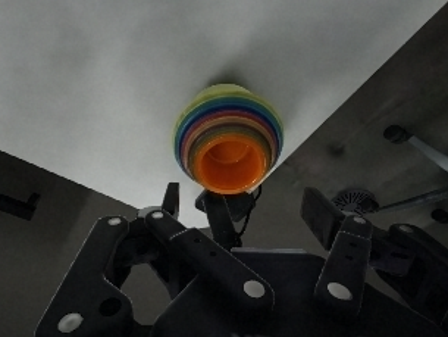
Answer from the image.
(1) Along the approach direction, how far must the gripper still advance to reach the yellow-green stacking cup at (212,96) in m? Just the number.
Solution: 0.019
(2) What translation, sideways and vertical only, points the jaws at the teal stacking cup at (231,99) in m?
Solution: left: 0.006, up: 0.059
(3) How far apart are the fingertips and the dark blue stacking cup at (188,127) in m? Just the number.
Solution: 0.055
